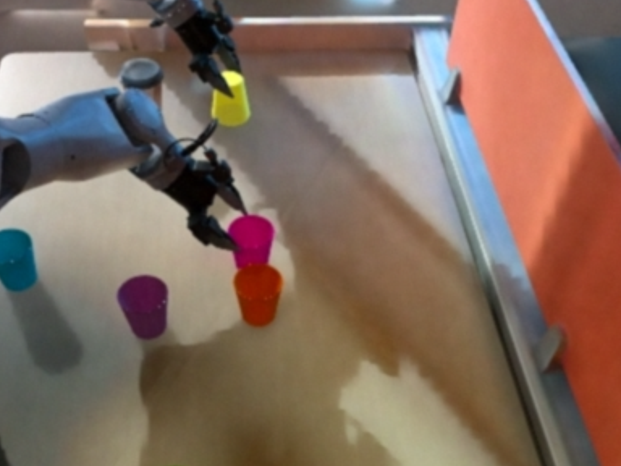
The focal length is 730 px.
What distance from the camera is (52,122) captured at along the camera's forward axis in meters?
0.900

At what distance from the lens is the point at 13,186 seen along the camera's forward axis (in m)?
0.855

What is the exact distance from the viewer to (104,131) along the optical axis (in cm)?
97.1

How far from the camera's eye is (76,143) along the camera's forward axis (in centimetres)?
92.0

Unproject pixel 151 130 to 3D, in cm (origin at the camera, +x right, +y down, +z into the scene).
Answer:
(-22.4, -14.0, 105.3)

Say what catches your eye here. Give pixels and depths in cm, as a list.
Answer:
- purple plastic cup (138, 296): 115.6 cm
- orange plastic cup (249, 280): 118.1 cm
- yellow plastic cup (222, 105): 148.4 cm
- blue plastic cup (8, 245): 121.0 cm

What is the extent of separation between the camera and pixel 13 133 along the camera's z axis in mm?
822

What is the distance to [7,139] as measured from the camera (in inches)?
31.70

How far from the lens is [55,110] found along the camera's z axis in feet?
3.028

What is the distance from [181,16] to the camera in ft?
4.509
